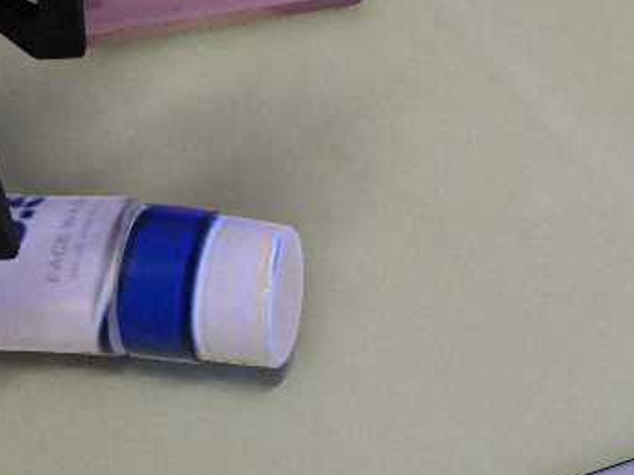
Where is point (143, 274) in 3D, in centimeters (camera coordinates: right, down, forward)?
(-4.6, 1.0, 43.1)

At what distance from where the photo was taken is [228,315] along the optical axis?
425 millimetres

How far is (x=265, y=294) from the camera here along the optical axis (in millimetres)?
423

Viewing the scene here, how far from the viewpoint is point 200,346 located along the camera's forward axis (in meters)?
0.433

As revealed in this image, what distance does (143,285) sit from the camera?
430 mm

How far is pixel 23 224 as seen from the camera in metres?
0.445

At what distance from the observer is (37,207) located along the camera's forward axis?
0.449 metres

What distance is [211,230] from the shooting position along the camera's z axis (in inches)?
17.15

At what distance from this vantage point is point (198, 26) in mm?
520

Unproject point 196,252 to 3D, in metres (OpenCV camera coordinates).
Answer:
(-0.032, 0.004, 0.431)

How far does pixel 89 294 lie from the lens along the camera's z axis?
0.432 m
